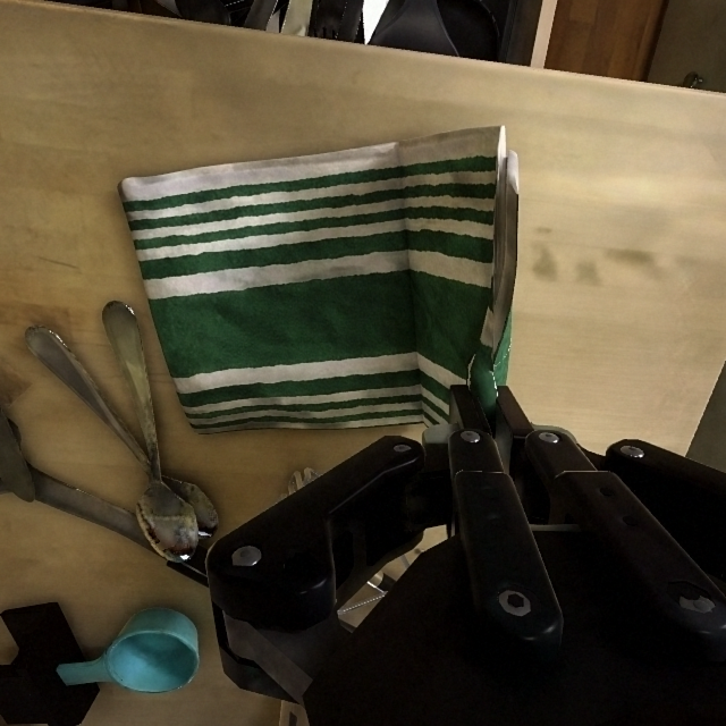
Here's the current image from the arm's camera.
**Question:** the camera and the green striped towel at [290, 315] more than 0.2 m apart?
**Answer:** Yes

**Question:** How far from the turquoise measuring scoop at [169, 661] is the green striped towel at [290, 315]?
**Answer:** About 0.329 m

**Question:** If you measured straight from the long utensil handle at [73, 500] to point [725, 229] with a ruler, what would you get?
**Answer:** About 0.482 m

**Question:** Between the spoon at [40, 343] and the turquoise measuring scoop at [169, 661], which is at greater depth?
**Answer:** The turquoise measuring scoop

